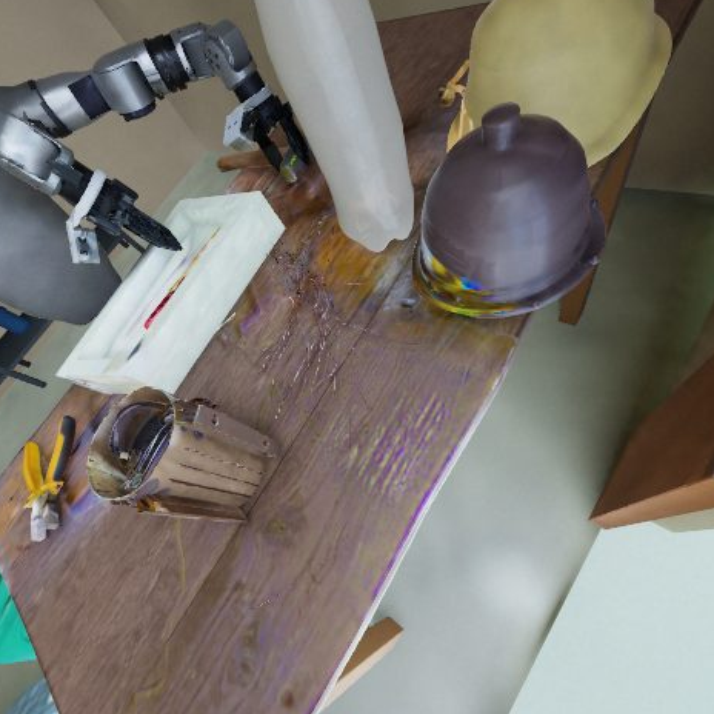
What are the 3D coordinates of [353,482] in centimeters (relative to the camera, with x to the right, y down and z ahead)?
(-0.3, 14.3, 36.4)

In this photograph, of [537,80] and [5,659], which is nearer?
[537,80]

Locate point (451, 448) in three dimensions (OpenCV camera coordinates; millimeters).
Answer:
(99, 99, 344)

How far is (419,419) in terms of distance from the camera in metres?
0.373

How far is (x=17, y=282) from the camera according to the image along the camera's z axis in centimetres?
60.5

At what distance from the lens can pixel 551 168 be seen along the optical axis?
0.290m

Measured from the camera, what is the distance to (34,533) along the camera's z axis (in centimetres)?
48.2

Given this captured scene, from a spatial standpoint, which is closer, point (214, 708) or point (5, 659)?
point (214, 708)

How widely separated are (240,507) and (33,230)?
578 mm

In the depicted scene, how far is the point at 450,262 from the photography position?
0.355m

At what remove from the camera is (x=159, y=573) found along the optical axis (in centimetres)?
39.6

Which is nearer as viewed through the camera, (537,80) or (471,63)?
(537,80)

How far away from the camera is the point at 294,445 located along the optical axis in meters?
0.415

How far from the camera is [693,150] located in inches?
45.76

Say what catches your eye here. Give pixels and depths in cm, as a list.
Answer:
- dark purplish-grey dome (523, 243): 31.3 cm
- pale shallow crate (188, 320): 53.6 cm
- brown slatted cylinder (205, 480): 33.9 cm

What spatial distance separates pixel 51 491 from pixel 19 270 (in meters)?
0.371

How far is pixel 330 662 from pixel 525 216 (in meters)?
0.432

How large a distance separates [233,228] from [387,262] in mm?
248
